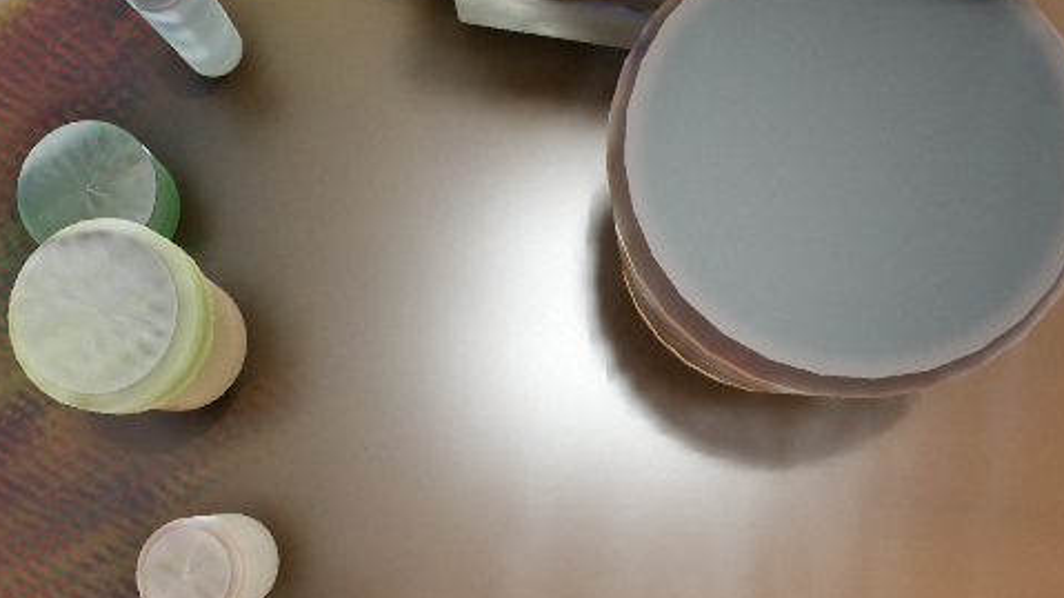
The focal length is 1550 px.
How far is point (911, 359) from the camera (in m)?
0.26
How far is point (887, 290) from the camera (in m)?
0.26
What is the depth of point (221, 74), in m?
0.38
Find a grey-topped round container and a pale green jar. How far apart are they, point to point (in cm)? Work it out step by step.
Grey-topped round container: at (936, 185), depth: about 26.0 cm
Pale green jar: at (127, 332), depth: about 30.0 cm
Gap across the image: about 14.6 cm
Depth gap = 30.0 - 26.0 = 4.0 cm
Distance = sqrt(gap across the image^2 + depth gap^2) = sqrt(14.6^2 + 4.0^2) = 15.1 cm
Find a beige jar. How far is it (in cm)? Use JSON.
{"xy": [196, 583], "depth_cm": 31.4}
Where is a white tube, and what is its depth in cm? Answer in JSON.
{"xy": [198, 18], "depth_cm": 33.7}
